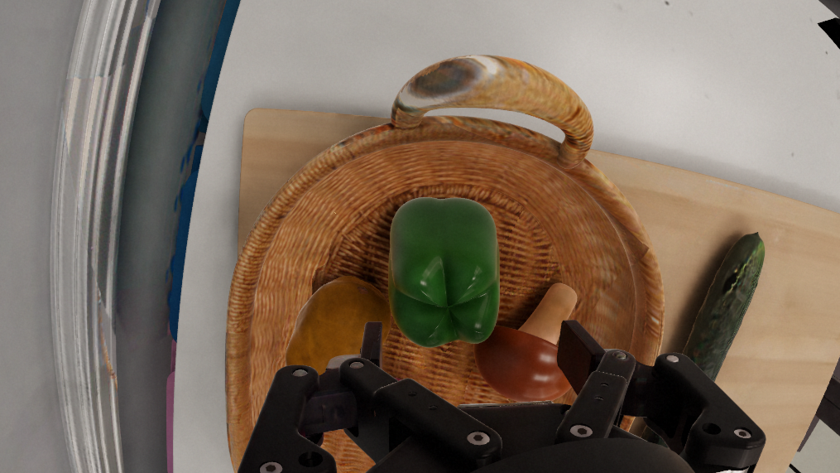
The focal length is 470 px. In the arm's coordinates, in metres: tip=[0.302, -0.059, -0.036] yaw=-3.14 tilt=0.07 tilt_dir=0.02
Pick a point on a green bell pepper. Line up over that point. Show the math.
Green bell pepper: at (463, 300)
Where the gripper would land: (468, 308)
Error right in the picture ≈ -0.003 m
Error up in the picture ≈ 0.005 m
Picture right, in the arm's axes = (cos(yaw), sin(yaw)) = (cos(-3.14), sin(-3.14)) = (-1.000, -0.002)
Picture up, in the arm's axes = (-sin(yaw), cos(yaw)) = (0.002, -1.000)
Move = error right · picture right + error up · picture up = -0.003 · (-1.000, -0.002) + 0.005 · (0.002, -1.000) = (0.003, -0.005) m
Goal = tip + move = (0.302, -0.059) + (0.003, -0.005) = (0.305, -0.064) m
Distance to move = √(0.003² + (-0.005)²) = 0.006 m
Lined up before moving (within 0.02 m)? 0.006 < 0.02, so yes
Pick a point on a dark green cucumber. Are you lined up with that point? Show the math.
Dark green cucumber: at (730, 283)
Where the gripper would land: (468, 308)
Error right in the picture ≈ 0.198 m
Error up in the picture ≈ -0.005 m, after correcting for the viewing angle (in raw pixels, the point is above the landing spot)
Picture right, in the arm's axes = (cos(yaw), sin(yaw)) = (cos(-3.14), sin(-3.14)) = (-1.000, -0.002)
Picture up, in the arm's axes = (-sin(yaw), cos(yaw)) = (0.002, -1.000)
Move = error right · picture right + error up · picture up = 0.198 · (-1.000, -0.002) + (-0.005) · (0.002, -1.000) = (-0.198, 0.005) m
Goal = tip + move = (0.302, -0.059) + (-0.198, 0.005) = (0.104, -0.054) m
Distance to move = √((-0.198)² + 0.005²) = 0.198 m
Lined up (within 0.02 m)? 0.198 ≥ 0.02, so no
